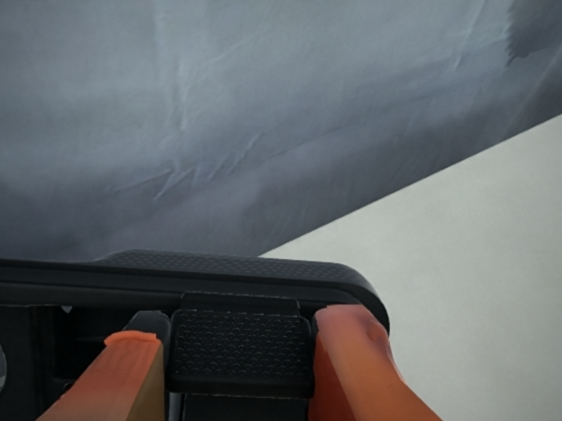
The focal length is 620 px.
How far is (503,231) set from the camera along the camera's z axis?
1.212 ft

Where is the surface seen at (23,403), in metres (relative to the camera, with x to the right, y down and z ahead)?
(-0.057, 0.043, 0.139)

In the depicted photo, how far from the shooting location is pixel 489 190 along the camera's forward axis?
0.384 metres

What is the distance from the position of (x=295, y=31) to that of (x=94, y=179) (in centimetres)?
13.4

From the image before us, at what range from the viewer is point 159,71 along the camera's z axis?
0.298 m

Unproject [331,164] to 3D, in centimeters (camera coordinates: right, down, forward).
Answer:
(4.0, -3.7, 50.0)

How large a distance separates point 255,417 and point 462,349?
0.205 metres

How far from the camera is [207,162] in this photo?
388mm

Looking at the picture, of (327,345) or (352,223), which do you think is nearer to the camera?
(327,345)

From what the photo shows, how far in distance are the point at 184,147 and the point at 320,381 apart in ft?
0.891

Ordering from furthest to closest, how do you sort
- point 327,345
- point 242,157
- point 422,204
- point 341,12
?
point 242,157 > point 422,204 > point 341,12 > point 327,345

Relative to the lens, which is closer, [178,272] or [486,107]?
[178,272]

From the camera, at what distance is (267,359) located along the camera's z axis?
112 mm

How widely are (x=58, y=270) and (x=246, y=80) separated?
22.8 cm

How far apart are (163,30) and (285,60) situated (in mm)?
91

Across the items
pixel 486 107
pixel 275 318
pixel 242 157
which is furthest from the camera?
pixel 486 107

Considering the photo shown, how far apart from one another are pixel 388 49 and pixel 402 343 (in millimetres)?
188

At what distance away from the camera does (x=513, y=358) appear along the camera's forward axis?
1.075 ft

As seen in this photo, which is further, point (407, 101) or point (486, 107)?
point (486, 107)

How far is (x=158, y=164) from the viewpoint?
1.174ft

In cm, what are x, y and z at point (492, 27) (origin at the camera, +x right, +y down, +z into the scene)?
(14.5, -12.5, 43.1)

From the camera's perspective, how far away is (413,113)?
0.485m

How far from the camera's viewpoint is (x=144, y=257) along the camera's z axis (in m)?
0.145
